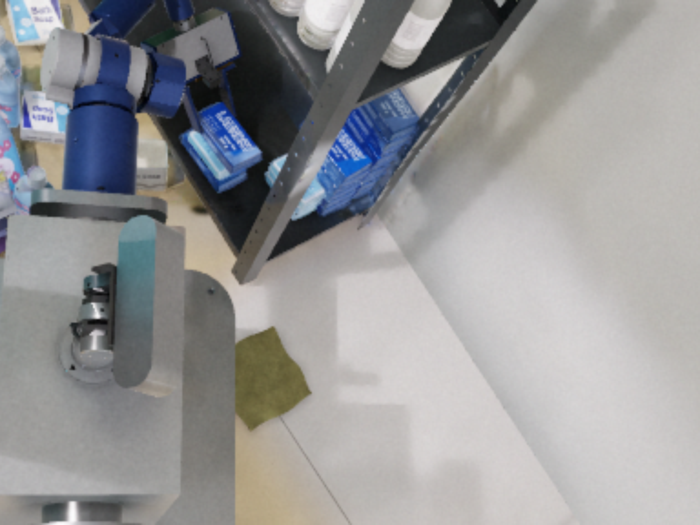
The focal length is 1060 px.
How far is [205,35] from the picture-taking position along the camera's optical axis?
177.2cm

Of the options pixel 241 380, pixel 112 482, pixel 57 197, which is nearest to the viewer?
pixel 112 482

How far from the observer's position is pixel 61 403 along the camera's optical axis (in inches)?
40.42

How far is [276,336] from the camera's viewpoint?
195.6 centimetres

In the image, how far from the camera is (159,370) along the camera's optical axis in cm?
88.6

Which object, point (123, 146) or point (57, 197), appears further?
point (123, 146)

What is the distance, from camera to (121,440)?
40.55 inches

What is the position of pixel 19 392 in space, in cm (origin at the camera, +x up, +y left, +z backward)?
(-12.5, 31.6, -102.0)

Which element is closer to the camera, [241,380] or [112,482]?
[112,482]

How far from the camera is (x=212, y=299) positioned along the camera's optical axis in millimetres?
1580

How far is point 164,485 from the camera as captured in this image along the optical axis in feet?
3.367

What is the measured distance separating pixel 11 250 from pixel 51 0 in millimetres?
1086

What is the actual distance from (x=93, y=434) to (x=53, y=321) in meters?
0.120

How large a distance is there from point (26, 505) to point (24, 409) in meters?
0.111

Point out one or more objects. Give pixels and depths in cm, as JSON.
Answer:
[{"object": "blue pack", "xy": [221, 126], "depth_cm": 186.3}, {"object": "olive green cloth", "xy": [268, 372], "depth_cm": 192.8}]

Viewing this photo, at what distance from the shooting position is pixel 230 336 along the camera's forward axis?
1.568 metres

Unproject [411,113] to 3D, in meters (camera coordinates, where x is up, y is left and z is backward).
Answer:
(0.251, -0.103, -1.789)

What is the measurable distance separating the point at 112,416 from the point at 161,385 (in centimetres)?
16.5
